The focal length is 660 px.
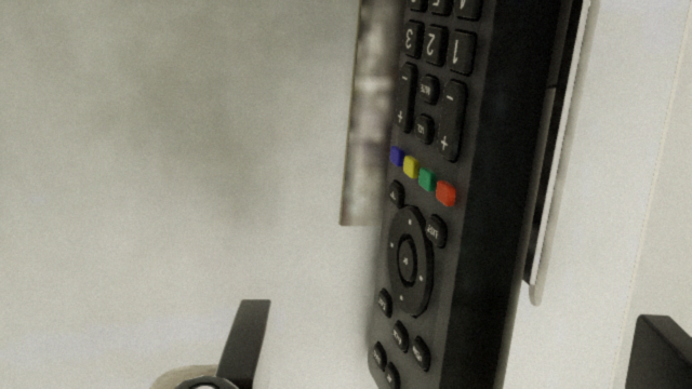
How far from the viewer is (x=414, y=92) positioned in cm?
16.6

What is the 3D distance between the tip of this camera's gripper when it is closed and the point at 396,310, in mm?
15

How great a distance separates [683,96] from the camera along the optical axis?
241 millimetres

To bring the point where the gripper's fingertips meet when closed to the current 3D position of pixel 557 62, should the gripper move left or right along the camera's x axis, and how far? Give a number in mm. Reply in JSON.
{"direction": "right", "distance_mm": 20}

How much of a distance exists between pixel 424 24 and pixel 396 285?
6.8cm

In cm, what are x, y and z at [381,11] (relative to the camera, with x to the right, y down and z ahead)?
(0.9, -4.8, 17.5)

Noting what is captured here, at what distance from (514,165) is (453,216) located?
0.056 feet

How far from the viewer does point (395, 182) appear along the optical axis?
0.590ft

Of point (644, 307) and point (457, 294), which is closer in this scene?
point (457, 294)

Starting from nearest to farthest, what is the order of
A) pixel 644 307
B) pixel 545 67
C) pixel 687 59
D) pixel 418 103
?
pixel 545 67 → pixel 418 103 → pixel 687 59 → pixel 644 307

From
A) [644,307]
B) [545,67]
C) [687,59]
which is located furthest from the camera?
[644,307]

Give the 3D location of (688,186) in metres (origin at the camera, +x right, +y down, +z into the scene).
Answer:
(0.131, -0.003, 0.255)

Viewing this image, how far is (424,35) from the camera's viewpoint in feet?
0.53

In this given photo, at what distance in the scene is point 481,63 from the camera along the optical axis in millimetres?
134

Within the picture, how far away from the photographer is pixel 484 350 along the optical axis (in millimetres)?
155

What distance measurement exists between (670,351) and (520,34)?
7.3 cm

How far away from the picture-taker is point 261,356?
0.13 metres

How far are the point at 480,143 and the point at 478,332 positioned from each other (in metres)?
0.04

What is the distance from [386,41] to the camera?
178 millimetres

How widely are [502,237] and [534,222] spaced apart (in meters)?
0.02

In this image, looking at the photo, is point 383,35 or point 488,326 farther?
point 383,35

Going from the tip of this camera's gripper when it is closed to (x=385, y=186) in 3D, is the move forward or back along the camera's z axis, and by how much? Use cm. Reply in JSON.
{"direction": "forward", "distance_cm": 2.1}

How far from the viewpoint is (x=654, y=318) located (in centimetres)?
15.2

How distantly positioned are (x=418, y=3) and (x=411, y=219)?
0.173 feet

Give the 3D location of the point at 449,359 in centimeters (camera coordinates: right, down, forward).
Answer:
(2.4, 3.8, 15.2)

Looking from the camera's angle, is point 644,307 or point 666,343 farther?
point 644,307

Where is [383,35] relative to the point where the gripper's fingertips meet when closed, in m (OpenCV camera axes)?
(-0.015, -0.075, 0.007)
